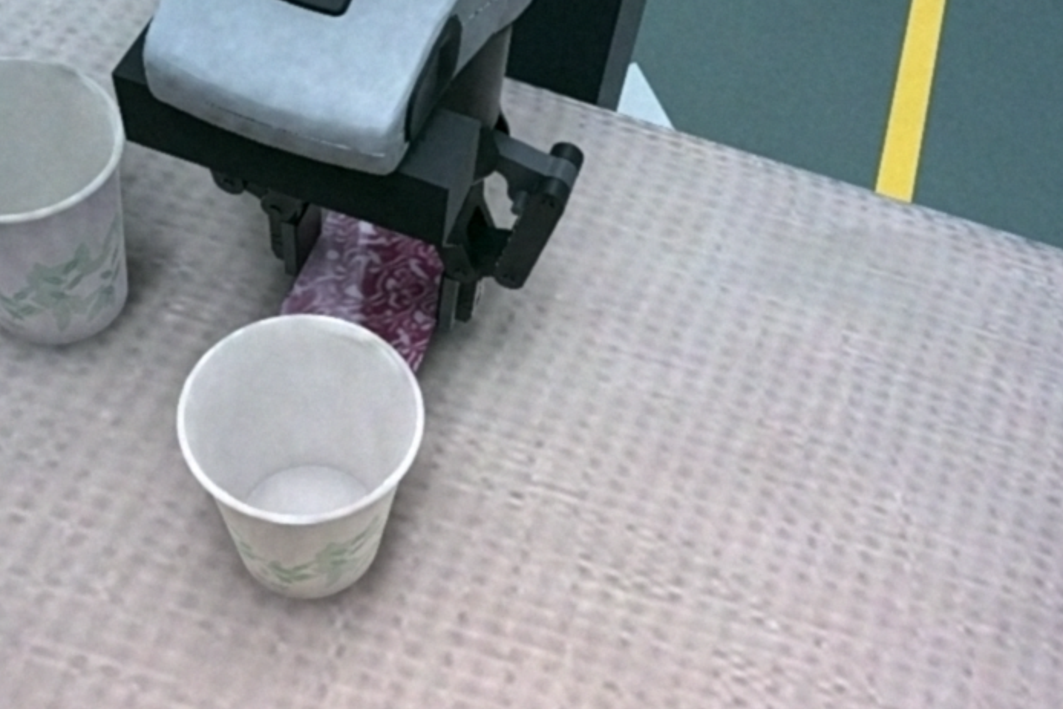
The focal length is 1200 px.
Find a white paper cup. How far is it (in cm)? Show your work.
Pixel: (290, 394)
Opposite edges: (247, 326), (376, 551)
Span in the image = √((376 − 247)² + (551 − 326)²) = 259 px
True span ≈ 8.9 cm
Depth = focal length × true span / span in the image = 1200 × 8.9 / 259 = 41.2 cm
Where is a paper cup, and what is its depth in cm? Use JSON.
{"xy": [60, 238], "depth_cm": 40.0}
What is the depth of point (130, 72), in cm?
30.3
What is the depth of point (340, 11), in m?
0.28
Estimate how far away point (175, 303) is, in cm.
47.5
